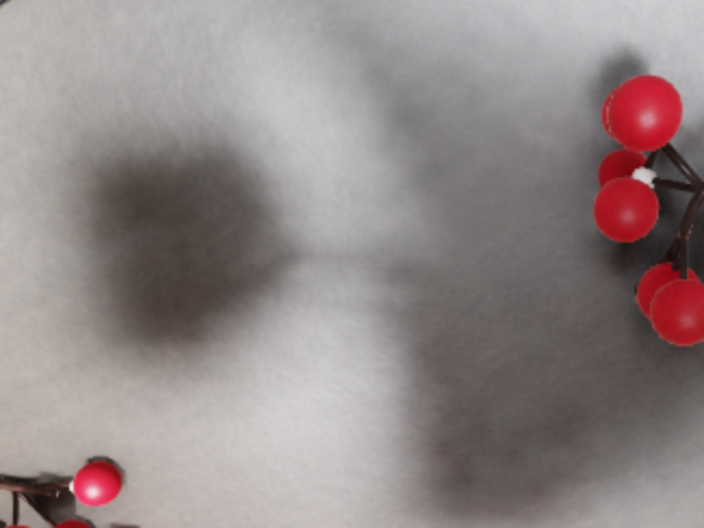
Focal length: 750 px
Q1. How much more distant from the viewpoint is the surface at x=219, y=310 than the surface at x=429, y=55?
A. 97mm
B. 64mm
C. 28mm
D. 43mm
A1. C.

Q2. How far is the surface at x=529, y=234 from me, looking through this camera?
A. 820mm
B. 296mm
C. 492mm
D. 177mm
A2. D.

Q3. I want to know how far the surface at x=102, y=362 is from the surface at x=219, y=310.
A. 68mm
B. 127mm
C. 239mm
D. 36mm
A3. D.

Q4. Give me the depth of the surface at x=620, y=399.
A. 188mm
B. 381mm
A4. A.

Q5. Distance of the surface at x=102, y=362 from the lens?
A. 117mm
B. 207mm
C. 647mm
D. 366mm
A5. B.

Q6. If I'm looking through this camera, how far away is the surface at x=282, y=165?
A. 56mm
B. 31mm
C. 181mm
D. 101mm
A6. C.

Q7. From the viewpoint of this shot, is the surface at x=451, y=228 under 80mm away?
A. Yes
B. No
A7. B.

